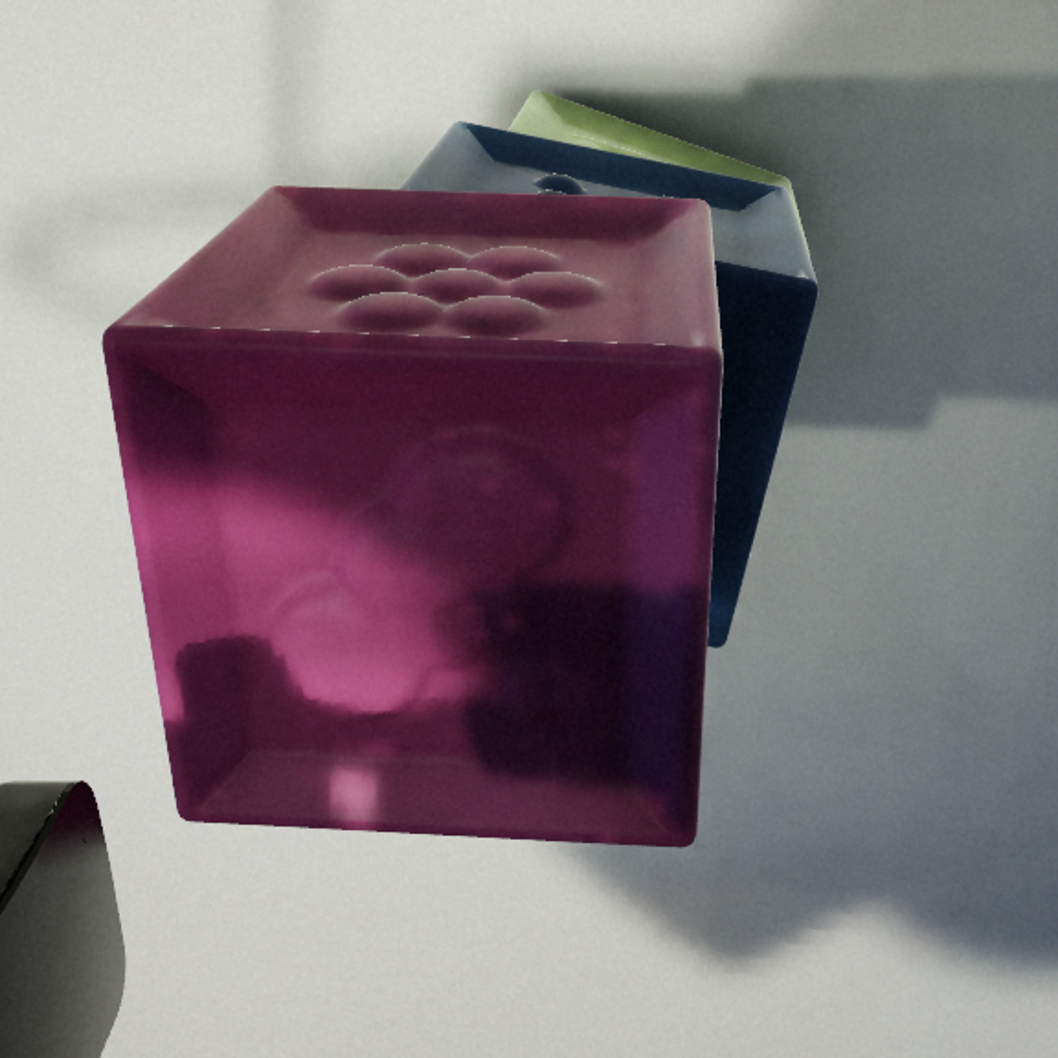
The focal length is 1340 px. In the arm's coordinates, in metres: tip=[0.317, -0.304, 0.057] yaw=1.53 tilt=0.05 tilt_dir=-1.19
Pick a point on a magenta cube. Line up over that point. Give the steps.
Magenta cube: pixel (518, 570)
Spot straight below the gripper: (655, 681)
Offset right in the image ≈ -0.012 m
Offset up in the image ≈ 0.012 m
Image right, in the arm's axes = (cos(yaw), sin(yaw)) = (cos(1.53), sin(1.53)) = (0.041, 0.999)
Image up, in the arm's axes = (-sin(yaw), cos(yaw)) = (-0.999, 0.041)
Move = offset right × image right + offset up × image up = -0.012 × (0.041, 0.999) + 0.012 × (-0.999, 0.041) = (-0.012, -0.011) m
Goal = tip + move = (0.317, -0.304) + (-0.012, -0.011) = (0.305, -0.315) m
Length of the move = √((-0.012)² + (-0.011)²) = 0.016 m
Already lined up (within 0.02 m)? 0.016 < 0.02, so yes
